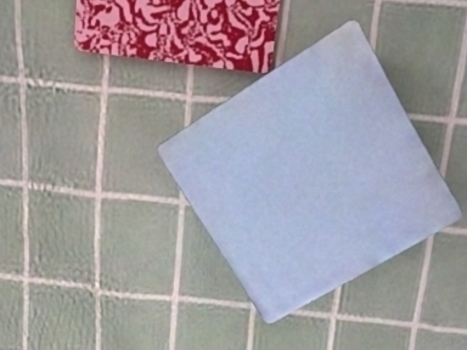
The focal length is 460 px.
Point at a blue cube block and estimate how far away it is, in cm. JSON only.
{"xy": [309, 190], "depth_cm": 14.1}
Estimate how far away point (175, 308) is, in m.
0.225
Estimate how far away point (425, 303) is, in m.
0.215
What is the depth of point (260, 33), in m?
0.194
